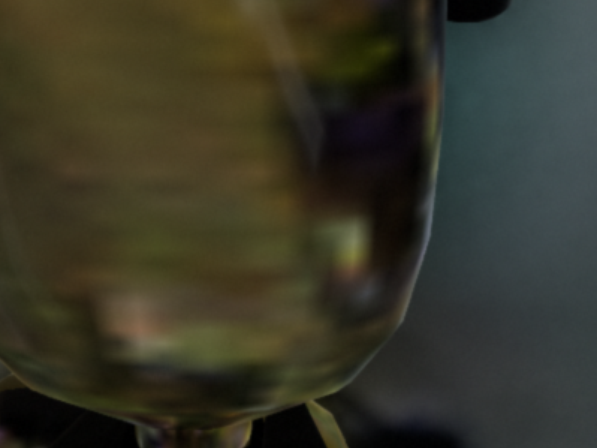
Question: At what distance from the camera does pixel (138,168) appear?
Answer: 9 cm

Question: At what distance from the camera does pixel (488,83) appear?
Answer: 15 cm

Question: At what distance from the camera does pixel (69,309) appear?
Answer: 10 cm

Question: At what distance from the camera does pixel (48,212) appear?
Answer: 9 cm

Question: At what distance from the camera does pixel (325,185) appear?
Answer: 9 cm

